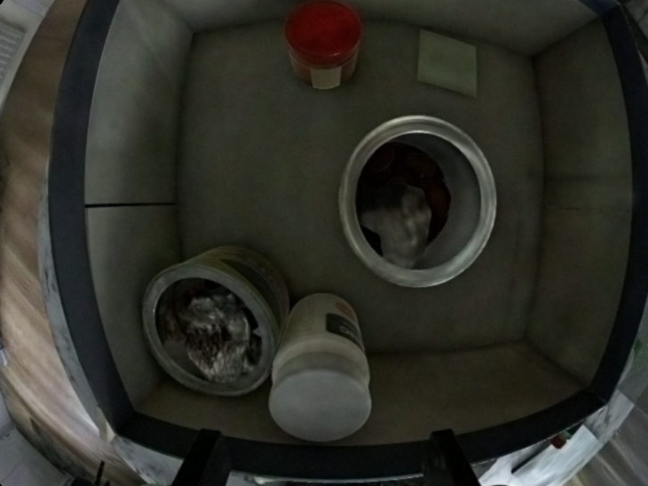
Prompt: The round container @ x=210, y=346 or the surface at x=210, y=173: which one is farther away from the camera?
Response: surface at x=210, y=173

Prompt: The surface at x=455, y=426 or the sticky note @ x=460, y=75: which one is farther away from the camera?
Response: sticky note @ x=460, y=75

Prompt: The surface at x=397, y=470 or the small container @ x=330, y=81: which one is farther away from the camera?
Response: small container @ x=330, y=81

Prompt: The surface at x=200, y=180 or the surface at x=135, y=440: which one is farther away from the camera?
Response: surface at x=200, y=180

